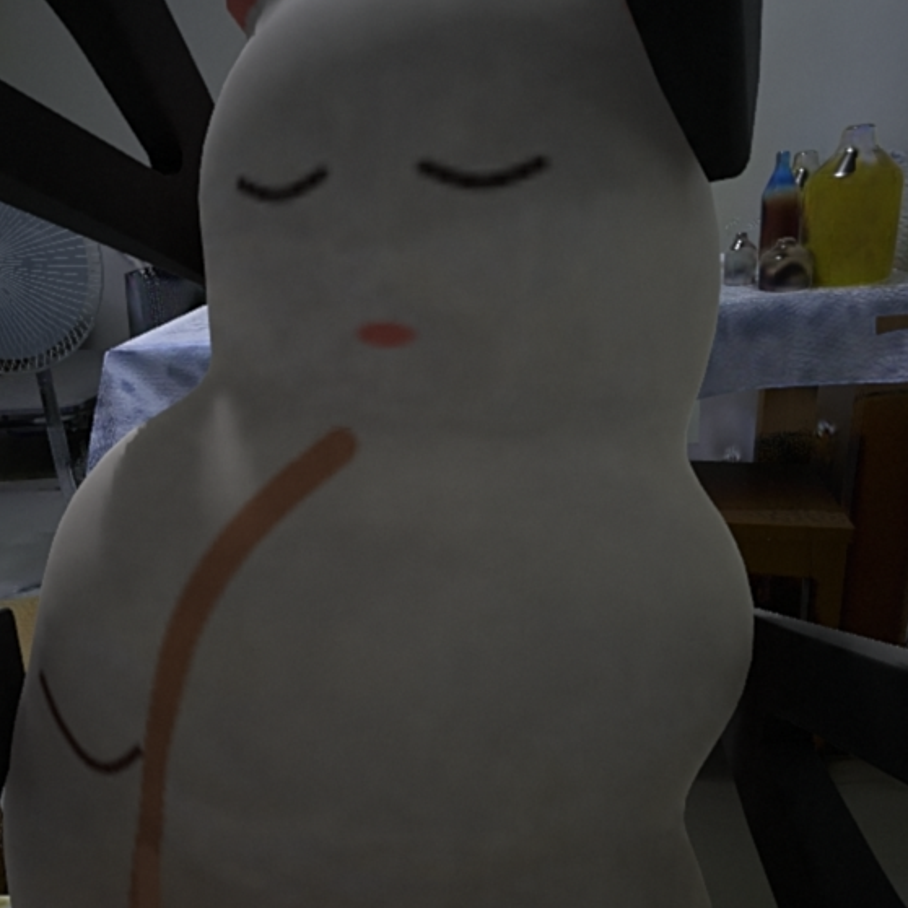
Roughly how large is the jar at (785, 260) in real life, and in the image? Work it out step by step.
True size ≈ 7.6 cm
Endpoints: (785, 239), (785, 292)
Size in pixels = 292 - 239 = 53 px
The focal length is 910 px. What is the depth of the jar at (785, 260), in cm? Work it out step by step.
Distance from the camera = focal length * true size / size in pixels = 910 * 7.6 / 53 = 130.5 cm
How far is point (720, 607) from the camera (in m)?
0.090
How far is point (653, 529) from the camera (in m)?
0.088
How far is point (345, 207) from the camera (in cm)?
7.8
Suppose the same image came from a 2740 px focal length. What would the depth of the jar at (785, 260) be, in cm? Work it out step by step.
Distance from the camera = focal length * true size / size in pixels = 2740 * 7.6 / 53 = 392.9 cm
